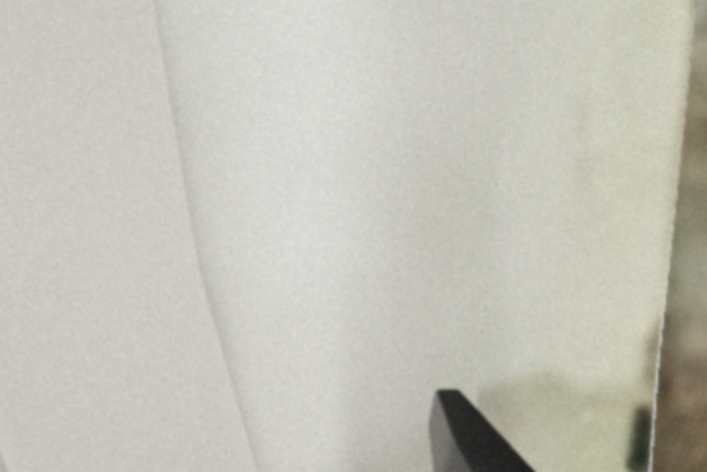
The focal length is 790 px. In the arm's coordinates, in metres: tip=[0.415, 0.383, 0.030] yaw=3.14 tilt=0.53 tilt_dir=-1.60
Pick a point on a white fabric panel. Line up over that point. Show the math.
White fabric panel: pixel (165, 453)
Where the gripper would land: (213, 335)
Error right in the picture ≈ -0.015 m
Error up in the picture ≈ -0.034 m
Picture right, in the arm's axes = (cos(yaw), sin(yaw)) = (cos(3.14), sin(3.14)) = (-1.000, 0.002)
Picture up, in the arm's axes = (-sin(yaw), cos(yaw)) = (-0.002, -1.000)
Move = error right * picture right + error up * picture up = -0.015 * (-1.000, 0.002) + (-0.034) * (-0.002, -1.000) = (0.015, 0.034) m
Target = tip + move = (0.415, 0.383) + (0.015, 0.034) = (0.430, 0.417) m
Length of the move = sqrt(0.015^2 + 0.034^2) = 0.037 m
Lined up already (within 0.02 m)? 0.037 >= 0.02, so no
